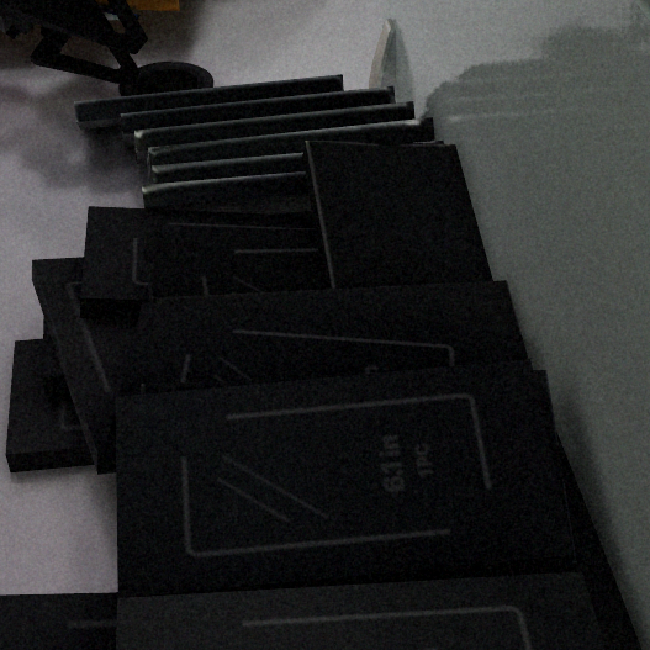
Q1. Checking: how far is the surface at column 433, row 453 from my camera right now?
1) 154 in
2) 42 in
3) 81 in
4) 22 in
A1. 4

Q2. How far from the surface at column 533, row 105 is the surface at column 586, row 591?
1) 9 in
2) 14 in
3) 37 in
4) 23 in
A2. 1

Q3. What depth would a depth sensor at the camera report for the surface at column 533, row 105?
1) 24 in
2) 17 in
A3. 1

